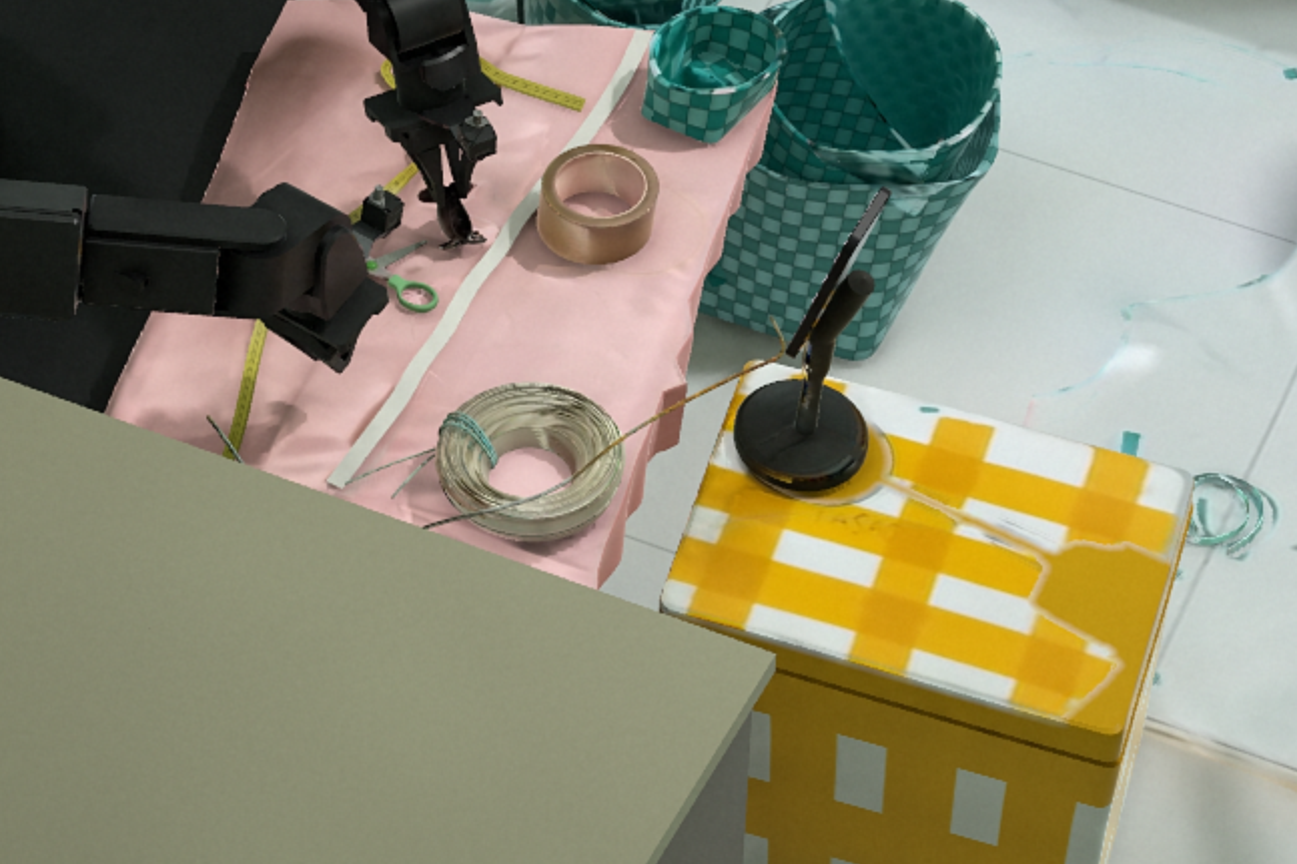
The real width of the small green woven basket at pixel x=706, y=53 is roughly 11 centimetres.
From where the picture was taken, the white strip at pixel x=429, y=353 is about 348 centimetres away.
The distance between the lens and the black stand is 334 centimetres.
